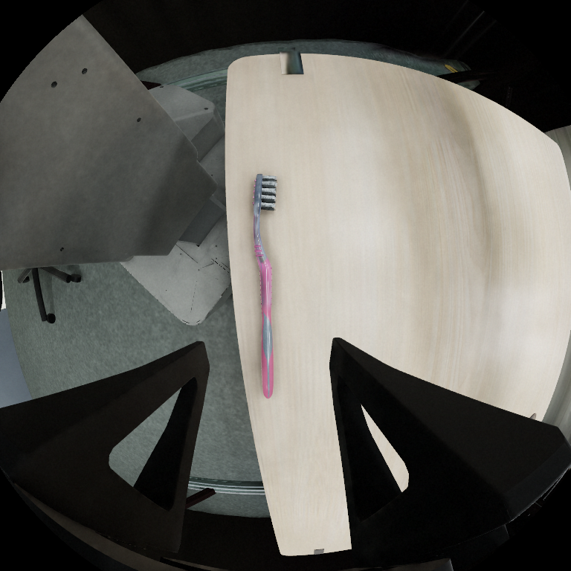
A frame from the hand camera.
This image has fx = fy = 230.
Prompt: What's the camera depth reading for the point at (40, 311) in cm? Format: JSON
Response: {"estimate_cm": 72.0}

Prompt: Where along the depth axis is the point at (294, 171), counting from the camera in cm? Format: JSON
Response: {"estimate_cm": 17.1}

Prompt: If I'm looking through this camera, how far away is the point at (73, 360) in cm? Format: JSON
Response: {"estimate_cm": 85.5}

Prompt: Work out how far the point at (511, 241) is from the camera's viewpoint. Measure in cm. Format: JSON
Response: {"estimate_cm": 17.8}

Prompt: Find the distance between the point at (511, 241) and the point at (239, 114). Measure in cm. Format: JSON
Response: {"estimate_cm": 32.1}

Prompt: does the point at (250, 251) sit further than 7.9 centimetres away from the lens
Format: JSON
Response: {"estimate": true}

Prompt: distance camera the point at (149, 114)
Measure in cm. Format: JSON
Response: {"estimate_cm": 13.8}

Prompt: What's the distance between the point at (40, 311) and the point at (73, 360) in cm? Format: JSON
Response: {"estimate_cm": 32.7}

